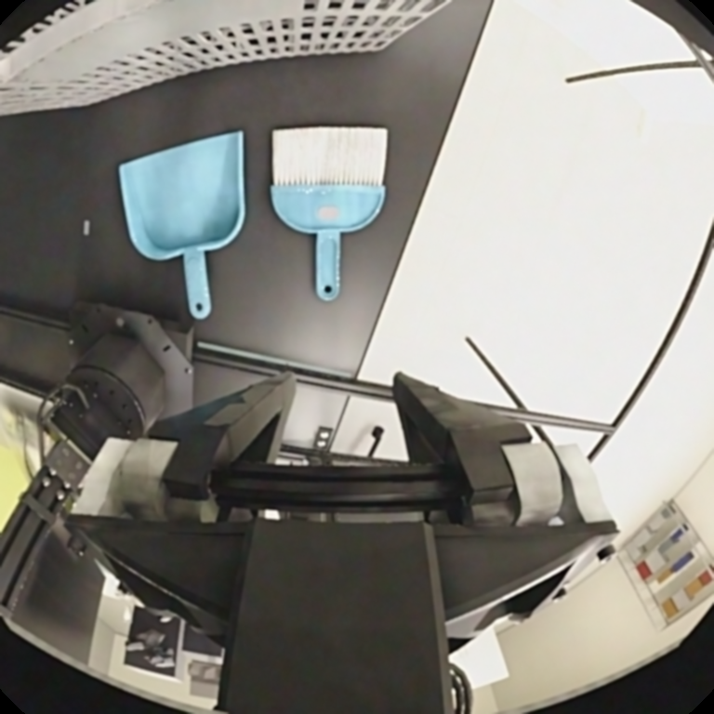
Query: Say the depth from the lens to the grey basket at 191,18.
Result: around 116 mm
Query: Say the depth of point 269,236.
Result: around 368 mm
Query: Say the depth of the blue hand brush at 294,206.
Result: around 347 mm
